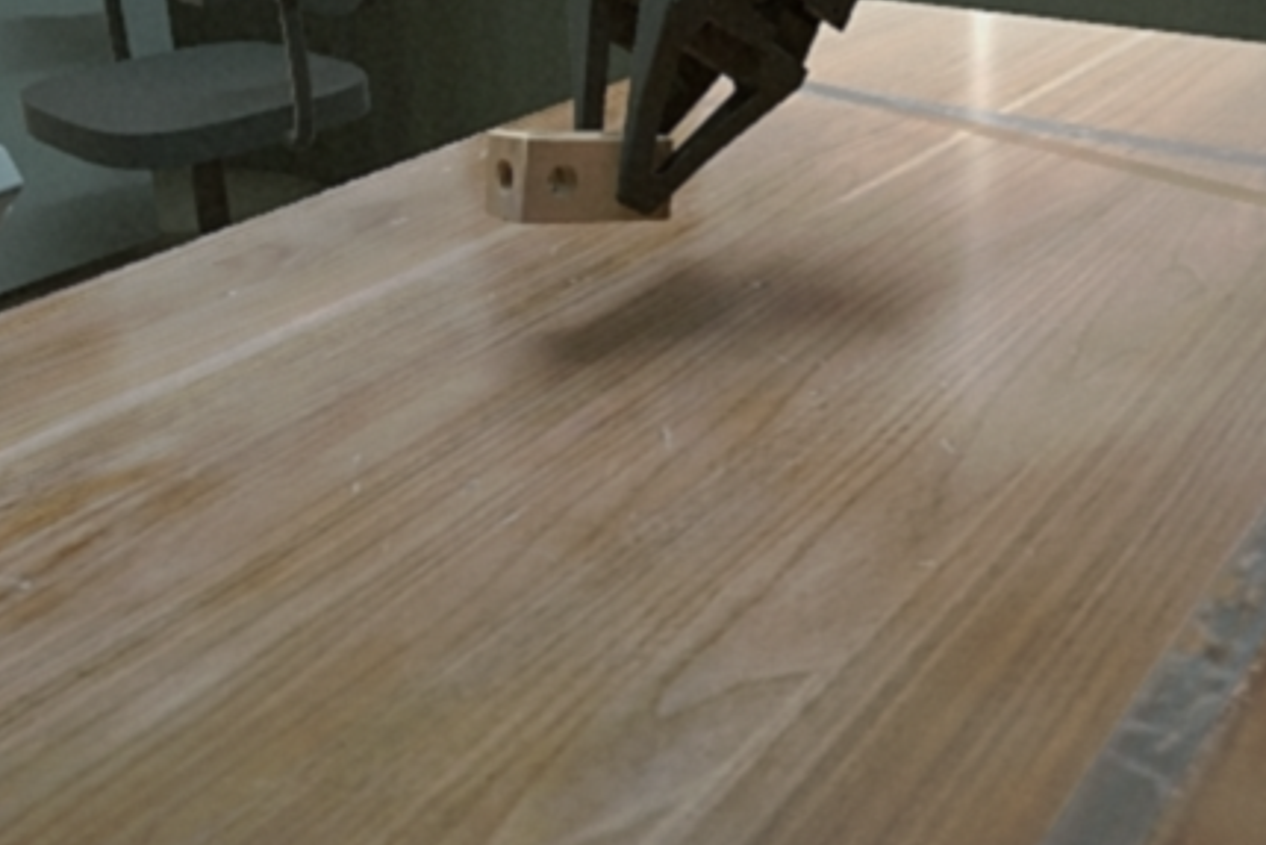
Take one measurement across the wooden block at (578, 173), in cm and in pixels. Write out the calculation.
Actual size ≈ 3.2 cm
Edge pixels: (578, 133), (578, 223)
Apparent size = 223 - 133 = 90 px
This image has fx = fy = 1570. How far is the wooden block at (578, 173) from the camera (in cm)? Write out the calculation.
Distance = focal length × actual size / apparent size = 1570 × 3.2 / 90 = 55.8 cm
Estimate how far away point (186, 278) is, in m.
0.644
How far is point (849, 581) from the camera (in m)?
0.421
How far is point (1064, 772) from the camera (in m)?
0.347
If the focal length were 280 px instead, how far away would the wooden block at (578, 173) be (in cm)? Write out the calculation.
Distance = focal length × actual size / apparent size = 280 × 3.2 / 90 = 10.0 cm
